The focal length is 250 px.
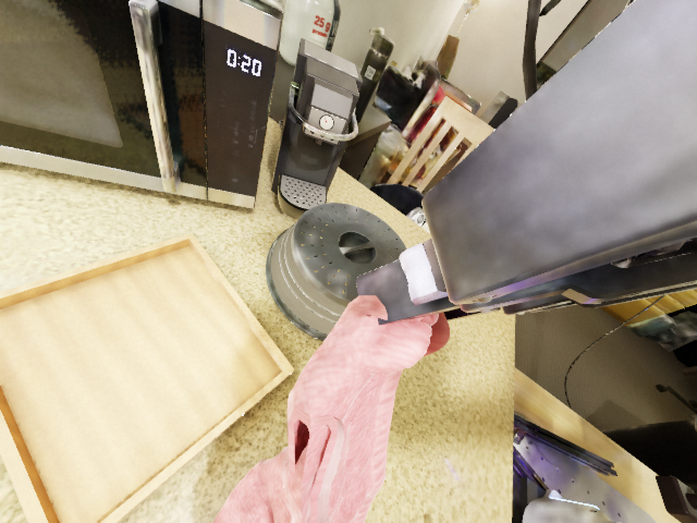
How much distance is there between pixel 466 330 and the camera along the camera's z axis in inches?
20.42

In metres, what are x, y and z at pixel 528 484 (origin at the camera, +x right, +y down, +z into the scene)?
(0.339, 0.419, 0.479)

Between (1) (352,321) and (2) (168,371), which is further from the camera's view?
(2) (168,371)

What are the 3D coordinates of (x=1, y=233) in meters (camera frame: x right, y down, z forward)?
(-0.420, -0.034, 0.308)

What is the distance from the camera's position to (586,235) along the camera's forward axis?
0.034 meters

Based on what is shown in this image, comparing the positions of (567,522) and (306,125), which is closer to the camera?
(306,125)

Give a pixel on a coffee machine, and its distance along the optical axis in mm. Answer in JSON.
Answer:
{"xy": [306, 125], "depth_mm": 369}

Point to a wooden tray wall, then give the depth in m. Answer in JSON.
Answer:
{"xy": [279, 357], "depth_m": 0.325}

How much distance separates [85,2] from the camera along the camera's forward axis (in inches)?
9.20

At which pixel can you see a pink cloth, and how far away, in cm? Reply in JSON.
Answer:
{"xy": [319, 412], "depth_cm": 8.1}

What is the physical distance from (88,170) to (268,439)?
435 mm

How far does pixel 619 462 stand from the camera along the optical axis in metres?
0.648

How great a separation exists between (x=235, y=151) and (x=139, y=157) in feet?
0.423

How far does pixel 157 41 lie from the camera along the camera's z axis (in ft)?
0.813

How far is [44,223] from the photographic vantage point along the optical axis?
0.332 m

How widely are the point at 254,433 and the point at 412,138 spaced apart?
1825 mm

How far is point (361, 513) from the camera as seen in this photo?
172 mm

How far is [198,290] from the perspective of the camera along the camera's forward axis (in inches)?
13.84

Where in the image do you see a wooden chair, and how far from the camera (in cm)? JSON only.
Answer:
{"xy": [472, 124], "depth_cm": 89.4}

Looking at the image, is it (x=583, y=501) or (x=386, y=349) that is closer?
(x=386, y=349)

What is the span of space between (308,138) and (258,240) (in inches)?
7.68
